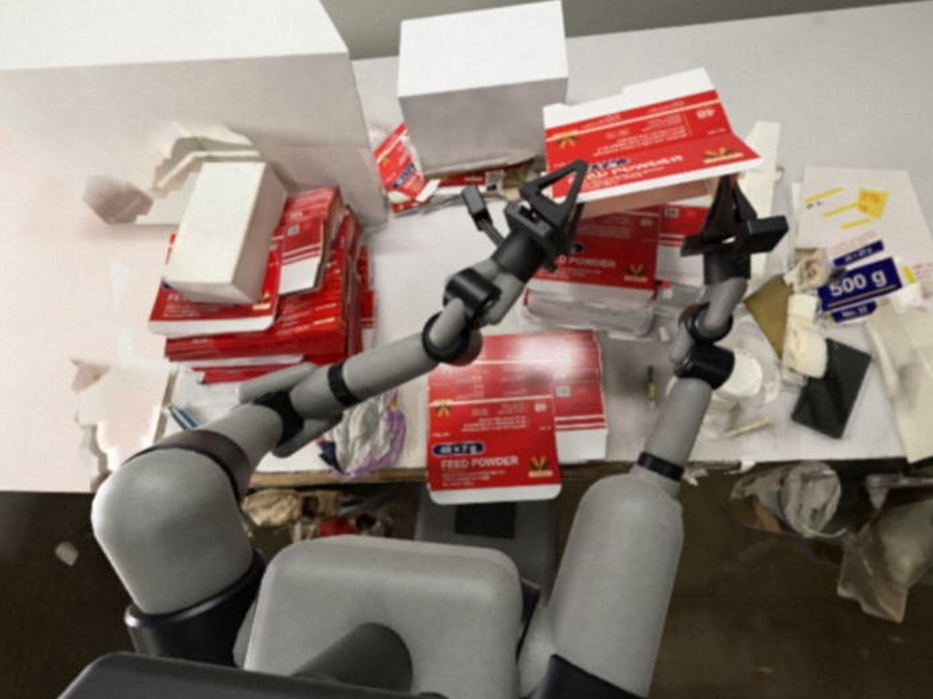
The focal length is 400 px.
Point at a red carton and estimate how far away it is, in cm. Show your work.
Position in the image: (504, 462)
Endpoints: (429, 449), (605, 436)
Size in the image = √((605 - 429)² + (449 - 436)²) = 176 px
Real size ≈ 31.7 cm
Depth = focal length × real size / size in the image = 400 × 31.7 / 176 = 72.0 cm
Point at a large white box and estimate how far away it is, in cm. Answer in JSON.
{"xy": [182, 77], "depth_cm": 65.3}
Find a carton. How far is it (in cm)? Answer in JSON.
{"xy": [296, 256], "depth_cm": 70.2}
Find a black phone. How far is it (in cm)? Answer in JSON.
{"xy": [842, 381], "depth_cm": 70.9}
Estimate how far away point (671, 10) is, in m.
1.279
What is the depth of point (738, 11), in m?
1.259
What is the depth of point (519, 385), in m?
0.751
